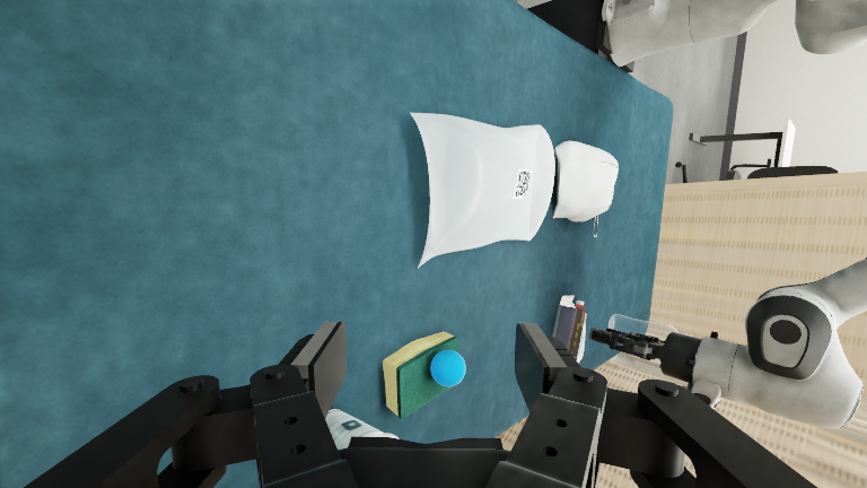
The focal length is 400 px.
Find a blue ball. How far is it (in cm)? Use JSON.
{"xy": [443, 364], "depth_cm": 48.9}
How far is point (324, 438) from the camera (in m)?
0.07
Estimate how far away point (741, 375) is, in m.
0.58
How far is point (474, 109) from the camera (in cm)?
55.6
